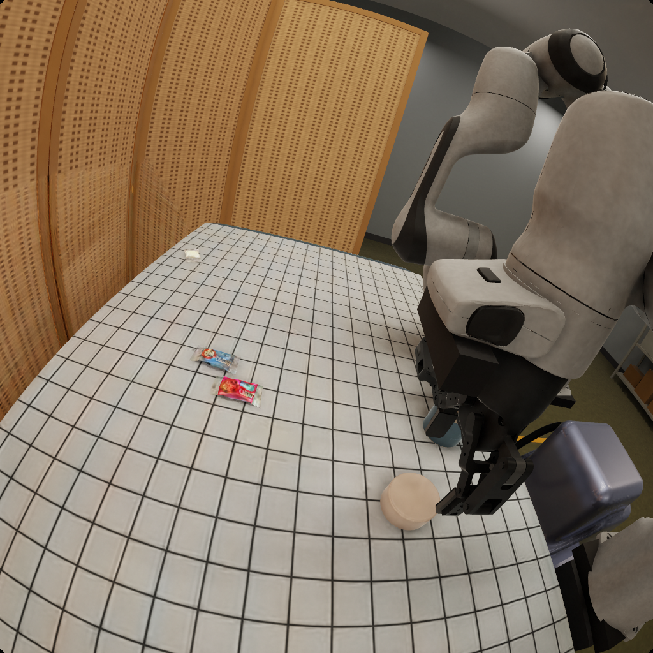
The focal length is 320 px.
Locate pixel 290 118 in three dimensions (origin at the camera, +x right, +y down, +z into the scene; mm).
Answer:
(-156, -902, 1164)

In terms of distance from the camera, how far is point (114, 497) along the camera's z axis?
0.743 feet

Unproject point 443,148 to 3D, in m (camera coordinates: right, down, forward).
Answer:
(0.174, -0.265, 0.396)

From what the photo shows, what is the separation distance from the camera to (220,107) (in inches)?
39.78

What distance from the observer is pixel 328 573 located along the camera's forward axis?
0.230 meters

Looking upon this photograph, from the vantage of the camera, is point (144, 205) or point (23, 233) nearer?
point (23, 233)

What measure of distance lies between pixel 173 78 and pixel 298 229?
89.5 cm

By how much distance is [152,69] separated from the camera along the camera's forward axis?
2.215ft

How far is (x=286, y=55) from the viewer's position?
991 millimetres

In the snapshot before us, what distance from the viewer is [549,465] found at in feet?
1.554

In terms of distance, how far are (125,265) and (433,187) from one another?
42.55 inches

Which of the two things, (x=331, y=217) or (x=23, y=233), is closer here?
(x=23, y=233)

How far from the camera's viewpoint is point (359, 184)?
1.356 meters

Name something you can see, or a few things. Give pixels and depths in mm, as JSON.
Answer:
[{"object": "red wrapped candy", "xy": [228, 391], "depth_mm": 380}, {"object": "blue wrapped candy", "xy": [228, 361], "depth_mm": 426}]

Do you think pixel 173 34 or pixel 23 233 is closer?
pixel 23 233

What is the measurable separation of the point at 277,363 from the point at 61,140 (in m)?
0.676

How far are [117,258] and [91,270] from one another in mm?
190

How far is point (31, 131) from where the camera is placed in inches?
12.83
